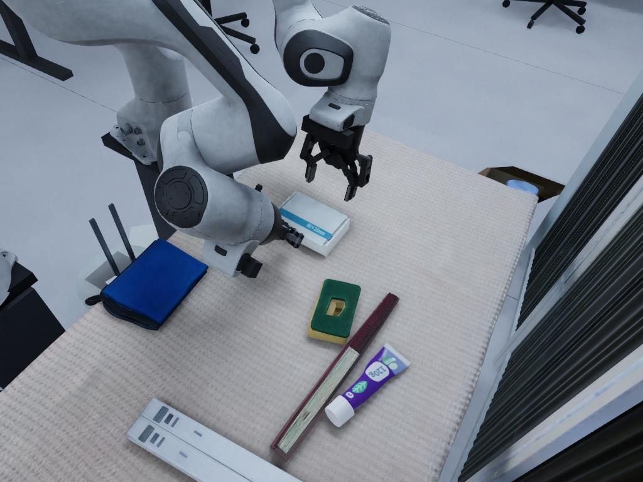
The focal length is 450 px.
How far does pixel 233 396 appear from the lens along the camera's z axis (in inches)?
27.23

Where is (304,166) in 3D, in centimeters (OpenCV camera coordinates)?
(-4.0, -17.5, 105.2)

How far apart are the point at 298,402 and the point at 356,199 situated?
0.467 meters

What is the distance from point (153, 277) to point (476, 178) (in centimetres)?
74.4

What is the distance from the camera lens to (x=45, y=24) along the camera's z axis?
408 millimetres

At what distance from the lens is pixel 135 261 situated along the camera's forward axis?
0.826 metres

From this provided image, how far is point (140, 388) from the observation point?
69.0 centimetres

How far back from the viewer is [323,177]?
1.030 m

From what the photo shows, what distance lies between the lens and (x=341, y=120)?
29.24 inches

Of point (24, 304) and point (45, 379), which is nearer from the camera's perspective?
point (45, 379)

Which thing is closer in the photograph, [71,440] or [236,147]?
[236,147]

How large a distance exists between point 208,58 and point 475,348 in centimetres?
61.4

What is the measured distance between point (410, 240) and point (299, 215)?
0.233 m

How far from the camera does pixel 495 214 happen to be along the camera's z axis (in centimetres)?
98.6

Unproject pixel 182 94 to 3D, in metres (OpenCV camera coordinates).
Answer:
(-0.286, -0.302, 0.927)

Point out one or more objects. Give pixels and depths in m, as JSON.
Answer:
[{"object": "long flat white box", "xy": [183, 450], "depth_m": 0.616}, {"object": "purple toothpaste tube", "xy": [375, 379], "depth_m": 0.699}, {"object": "yellow green sponge", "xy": [333, 295], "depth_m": 0.784}]

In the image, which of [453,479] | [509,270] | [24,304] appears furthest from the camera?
[453,479]

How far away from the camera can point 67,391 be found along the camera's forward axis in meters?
0.680
